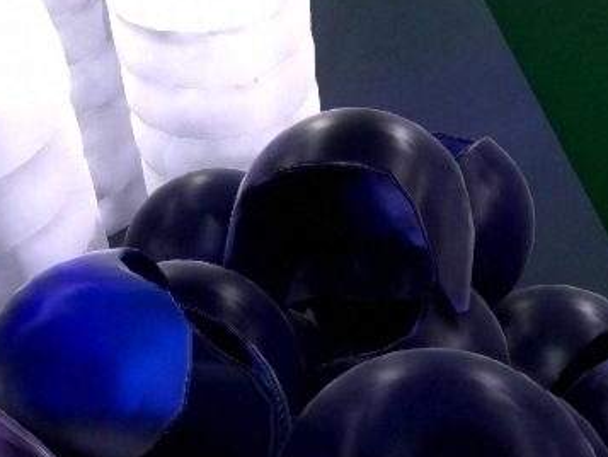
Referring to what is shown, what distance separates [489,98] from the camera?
88.0 cm

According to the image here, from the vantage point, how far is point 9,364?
13.53 inches

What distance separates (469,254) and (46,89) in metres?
0.183

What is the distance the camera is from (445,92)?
0.888m

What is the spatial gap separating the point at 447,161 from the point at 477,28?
481 mm

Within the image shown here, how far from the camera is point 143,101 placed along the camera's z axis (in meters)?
0.639

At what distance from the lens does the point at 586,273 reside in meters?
0.745

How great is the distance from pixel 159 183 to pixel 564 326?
0.238 meters

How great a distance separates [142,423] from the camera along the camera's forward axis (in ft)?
1.066

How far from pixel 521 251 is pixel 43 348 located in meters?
0.281

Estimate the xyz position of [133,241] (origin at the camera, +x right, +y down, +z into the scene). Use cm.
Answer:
(-8.4, 0.6, 58.7)

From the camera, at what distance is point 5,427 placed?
0.319 meters

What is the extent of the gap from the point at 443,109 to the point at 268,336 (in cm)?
43.9

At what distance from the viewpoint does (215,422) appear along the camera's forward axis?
414mm

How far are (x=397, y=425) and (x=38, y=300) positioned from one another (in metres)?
0.110

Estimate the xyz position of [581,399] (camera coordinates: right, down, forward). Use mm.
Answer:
(109, 68, 488)

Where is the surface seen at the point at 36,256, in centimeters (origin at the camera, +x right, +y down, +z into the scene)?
(-11.4, 1.2, 50.3)

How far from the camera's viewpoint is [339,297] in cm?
54.6
